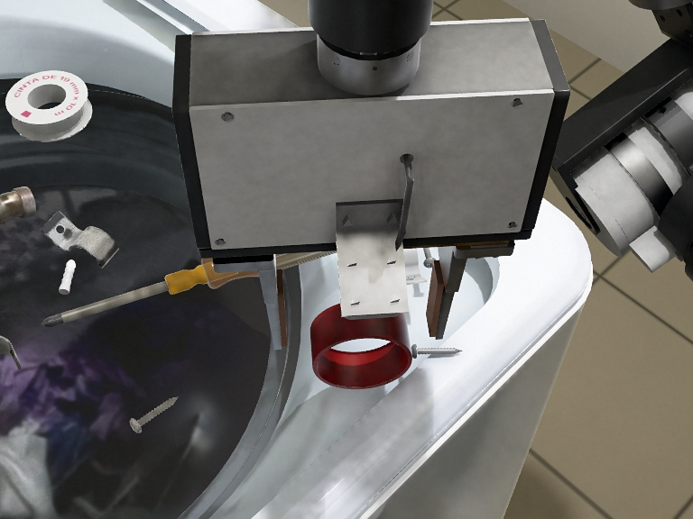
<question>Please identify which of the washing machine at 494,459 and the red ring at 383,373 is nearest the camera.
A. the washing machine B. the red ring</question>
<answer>B.</answer>
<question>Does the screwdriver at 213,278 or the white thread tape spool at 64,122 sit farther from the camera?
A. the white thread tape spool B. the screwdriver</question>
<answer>A.</answer>
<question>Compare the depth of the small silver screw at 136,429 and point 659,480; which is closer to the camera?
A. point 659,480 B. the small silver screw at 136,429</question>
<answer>B.</answer>
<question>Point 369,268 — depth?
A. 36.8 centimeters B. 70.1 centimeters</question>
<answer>A.</answer>
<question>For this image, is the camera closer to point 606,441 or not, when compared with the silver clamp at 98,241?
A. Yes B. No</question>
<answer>B.</answer>
